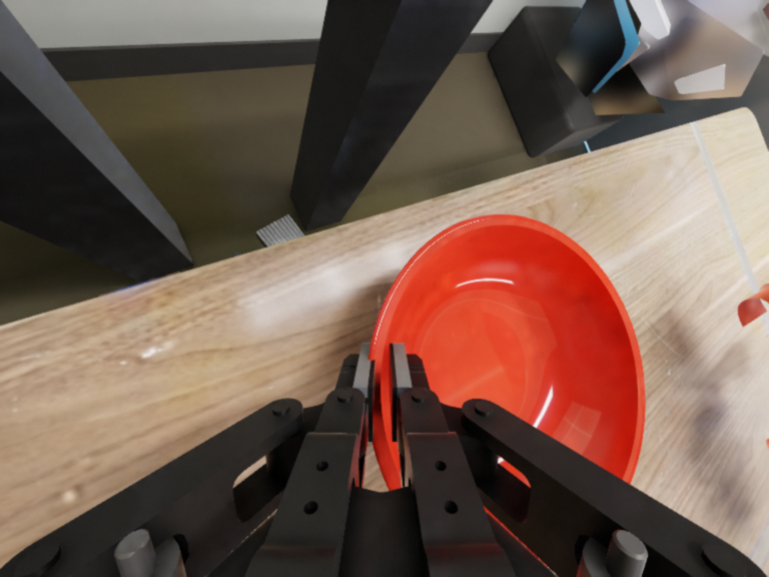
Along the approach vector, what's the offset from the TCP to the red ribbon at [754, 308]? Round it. To be level with the red ribbon at [754, 308], the gripper must still advance 0.15 meters.
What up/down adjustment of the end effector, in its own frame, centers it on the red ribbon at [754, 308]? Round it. The up/down move of the end effector in its own frame that lines it up with the red ribbon at [754, 308] is 0.02 meters down.
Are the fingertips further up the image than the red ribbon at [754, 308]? No.
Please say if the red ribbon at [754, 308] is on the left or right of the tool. The side of the gripper that the red ribbon at [754, 308] is on is the right.
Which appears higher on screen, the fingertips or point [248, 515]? In the picture, the fingertips appear higher than point [248, 515].
